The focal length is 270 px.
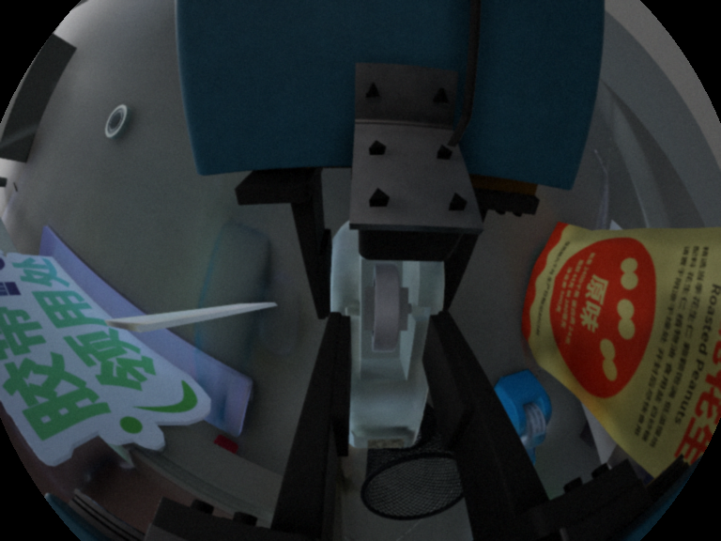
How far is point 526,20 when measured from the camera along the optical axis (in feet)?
0.134

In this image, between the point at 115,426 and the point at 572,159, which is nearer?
the point at 572,159

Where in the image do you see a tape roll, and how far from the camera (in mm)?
(391, 278), 102 mm

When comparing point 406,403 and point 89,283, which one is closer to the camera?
point 406,403

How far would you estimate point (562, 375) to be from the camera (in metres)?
0.181

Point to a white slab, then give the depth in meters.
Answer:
[121, 323], 0.091 meters

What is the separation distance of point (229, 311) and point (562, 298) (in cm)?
26.8

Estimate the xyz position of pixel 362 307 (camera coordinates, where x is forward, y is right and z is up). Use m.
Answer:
(0.146, 0.001, -0.020)

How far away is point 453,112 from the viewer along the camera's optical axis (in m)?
0.061

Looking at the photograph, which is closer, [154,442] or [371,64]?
[371,64]

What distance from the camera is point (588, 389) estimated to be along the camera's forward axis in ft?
0.488

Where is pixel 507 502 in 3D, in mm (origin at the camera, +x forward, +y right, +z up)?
(31, 27, -43)

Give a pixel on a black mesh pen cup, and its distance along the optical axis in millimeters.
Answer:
[393, 462], 152 millimeters

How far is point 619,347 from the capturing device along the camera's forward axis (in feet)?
0.401

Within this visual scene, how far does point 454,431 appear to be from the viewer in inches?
2.25

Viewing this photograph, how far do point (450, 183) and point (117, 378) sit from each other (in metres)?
0.289

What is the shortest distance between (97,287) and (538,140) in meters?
0.445

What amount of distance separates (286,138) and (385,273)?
6.1 centimetres

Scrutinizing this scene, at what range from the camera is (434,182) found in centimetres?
5.5

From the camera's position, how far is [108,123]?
0.212m
